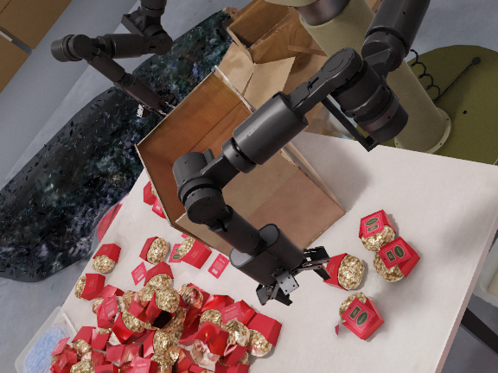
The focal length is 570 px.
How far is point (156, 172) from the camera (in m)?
1.28
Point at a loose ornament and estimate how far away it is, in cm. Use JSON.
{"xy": [259, 341], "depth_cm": 124.6}
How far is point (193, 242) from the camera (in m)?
1.51
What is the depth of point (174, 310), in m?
1.30
